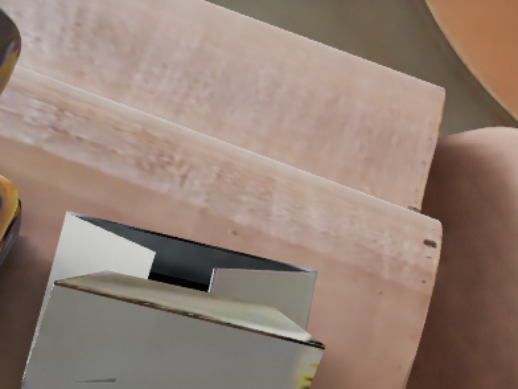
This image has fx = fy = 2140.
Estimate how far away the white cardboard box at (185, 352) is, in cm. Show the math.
Real span ~ 12.9 cm
Endpoints: (38, 317), (310, 382)
Span in the image = sqrt((310 - 38)**2 + (382 - 317)**2) = 280 px
Distance from the camera = focal length * real span / span in the image = 2140 * 12.9 / 280 = 98.6 cm
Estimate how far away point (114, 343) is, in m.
0.991
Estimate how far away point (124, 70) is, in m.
1.400
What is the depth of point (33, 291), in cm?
112.7
